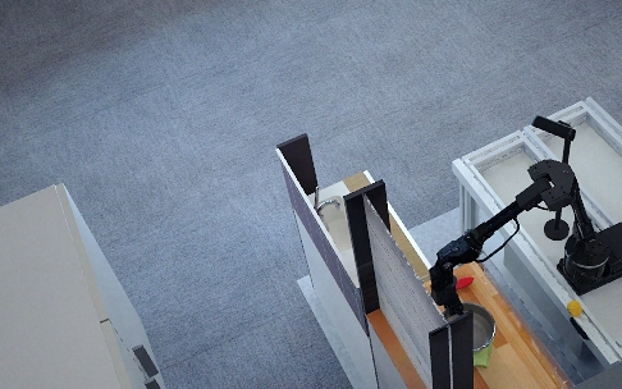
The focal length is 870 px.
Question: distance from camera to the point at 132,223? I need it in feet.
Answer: It's roughly 9.8ft from the lens.

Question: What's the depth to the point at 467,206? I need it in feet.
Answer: It's 7.7ft away.

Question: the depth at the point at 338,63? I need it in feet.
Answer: About 11.0ft.

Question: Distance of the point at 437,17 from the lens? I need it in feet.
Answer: 11.3ft from the camera.

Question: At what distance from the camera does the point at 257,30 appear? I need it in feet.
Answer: It's about 11.7ft away.

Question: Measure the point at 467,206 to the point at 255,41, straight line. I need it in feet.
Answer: Close to 4.9ft.

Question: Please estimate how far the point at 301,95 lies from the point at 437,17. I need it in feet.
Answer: roughly 2.1ft

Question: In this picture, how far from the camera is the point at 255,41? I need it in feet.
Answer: It's roughly 11.5ft from the lens.

